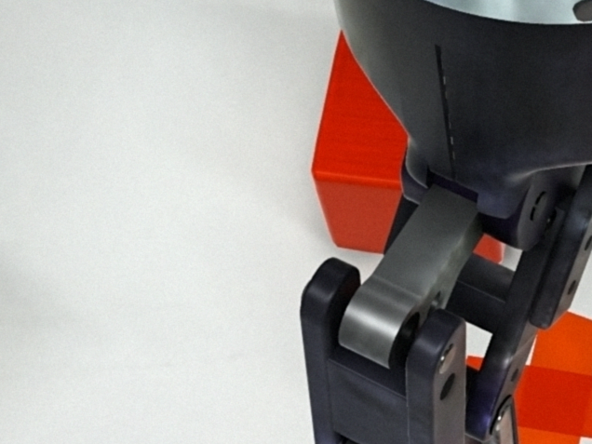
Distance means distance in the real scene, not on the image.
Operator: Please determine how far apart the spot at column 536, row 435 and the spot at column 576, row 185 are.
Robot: That's roughly 213mm.
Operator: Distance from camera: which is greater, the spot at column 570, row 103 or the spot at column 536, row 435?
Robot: My answer is the spot at column 536, row 435.
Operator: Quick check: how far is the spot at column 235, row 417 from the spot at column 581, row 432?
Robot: My estimate is 96mm.
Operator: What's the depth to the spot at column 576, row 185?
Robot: Roughly 347mm.
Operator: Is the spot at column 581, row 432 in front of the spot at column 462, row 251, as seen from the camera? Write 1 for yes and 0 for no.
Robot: 0
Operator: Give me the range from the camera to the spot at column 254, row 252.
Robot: Looks like 583mm.
